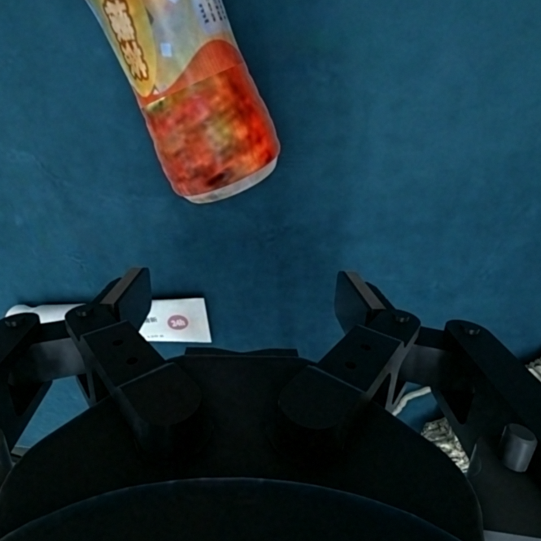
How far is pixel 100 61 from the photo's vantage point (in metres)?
0.182

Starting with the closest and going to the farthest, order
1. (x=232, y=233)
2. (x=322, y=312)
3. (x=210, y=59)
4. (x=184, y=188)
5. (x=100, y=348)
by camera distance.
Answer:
(x=100, y=348), (x=210, y=59), (x=184, y=188), (x=232, y=233), (x=322, y=312)

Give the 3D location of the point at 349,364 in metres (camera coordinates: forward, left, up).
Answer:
(0.080, -0.018, -0.021)

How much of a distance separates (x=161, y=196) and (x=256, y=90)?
109mm

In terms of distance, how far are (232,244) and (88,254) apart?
0.126 m

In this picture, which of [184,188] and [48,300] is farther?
[48,300]

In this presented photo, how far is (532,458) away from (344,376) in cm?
3.8

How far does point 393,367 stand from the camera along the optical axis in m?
0.088

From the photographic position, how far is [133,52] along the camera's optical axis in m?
0.130

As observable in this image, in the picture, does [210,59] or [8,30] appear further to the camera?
[8,30]

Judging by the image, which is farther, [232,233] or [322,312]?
[322,312]

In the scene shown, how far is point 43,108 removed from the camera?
0.653 ft

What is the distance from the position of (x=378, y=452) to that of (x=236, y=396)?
3.0 cm

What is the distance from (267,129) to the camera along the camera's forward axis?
16.1cm

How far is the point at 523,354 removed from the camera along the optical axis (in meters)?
0.298

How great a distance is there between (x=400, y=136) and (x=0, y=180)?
0.288 meters

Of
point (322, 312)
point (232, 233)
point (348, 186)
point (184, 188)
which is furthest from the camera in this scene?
point (322, 312)

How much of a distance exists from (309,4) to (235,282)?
0.628 feet

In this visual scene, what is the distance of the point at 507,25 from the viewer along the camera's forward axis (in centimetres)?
16.8

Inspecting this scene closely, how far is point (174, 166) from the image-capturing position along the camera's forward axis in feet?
0.513

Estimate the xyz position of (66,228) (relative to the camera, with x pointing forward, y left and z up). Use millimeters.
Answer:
(252, 168, 35)

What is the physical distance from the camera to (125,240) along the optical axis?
25.6cm

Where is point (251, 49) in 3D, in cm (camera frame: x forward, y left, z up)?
(17.7, 1.1, 12.6)
